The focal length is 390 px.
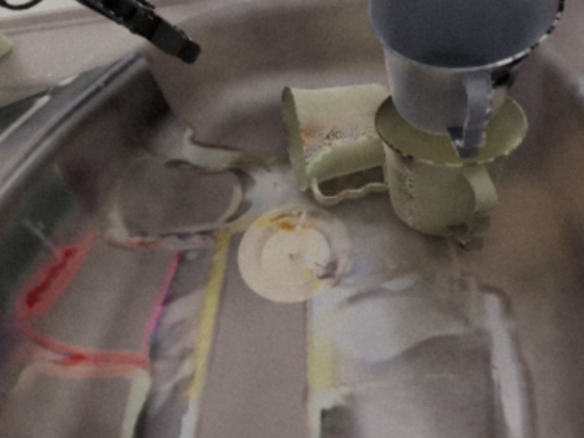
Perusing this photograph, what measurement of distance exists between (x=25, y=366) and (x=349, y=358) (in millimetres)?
203

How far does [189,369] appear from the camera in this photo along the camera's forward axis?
0.867ft

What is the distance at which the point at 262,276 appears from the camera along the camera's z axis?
29.5 centimetres

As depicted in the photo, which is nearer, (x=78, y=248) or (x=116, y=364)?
(x=116, y=364)

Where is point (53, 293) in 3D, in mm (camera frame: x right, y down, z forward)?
(-171, 49, 283)

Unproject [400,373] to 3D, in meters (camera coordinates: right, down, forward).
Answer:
(0.060, 0.083, 0.242)

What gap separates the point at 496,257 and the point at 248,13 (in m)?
0.32

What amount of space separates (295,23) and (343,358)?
315mm

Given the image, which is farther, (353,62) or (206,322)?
(353,62)

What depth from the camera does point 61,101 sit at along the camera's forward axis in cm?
29.8

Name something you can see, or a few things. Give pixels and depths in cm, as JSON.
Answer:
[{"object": "cream mug", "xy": [324, 152], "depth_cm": 28.7}, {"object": "grey mug", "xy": [445, 36], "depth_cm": 24.7}]

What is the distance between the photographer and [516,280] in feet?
0.84

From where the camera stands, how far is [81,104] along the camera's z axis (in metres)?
0.30

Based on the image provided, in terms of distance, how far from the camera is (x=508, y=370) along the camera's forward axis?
231mm

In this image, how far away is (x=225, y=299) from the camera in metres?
0.29

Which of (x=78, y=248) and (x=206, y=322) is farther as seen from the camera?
(x=78, y=248)

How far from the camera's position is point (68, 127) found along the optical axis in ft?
0.94

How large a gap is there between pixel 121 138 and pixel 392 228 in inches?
9.85
